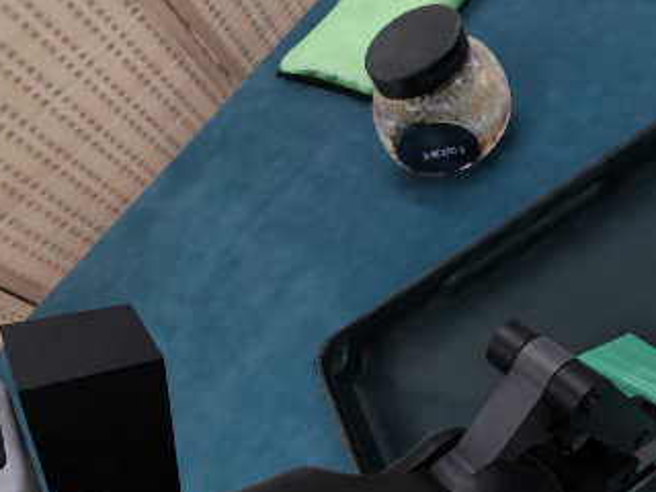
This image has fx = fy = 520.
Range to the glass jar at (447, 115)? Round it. 33 cm.
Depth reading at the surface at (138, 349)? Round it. 12 cm.
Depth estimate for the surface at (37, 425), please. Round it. 11 cm.
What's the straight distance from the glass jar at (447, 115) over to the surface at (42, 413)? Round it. 28 cm.
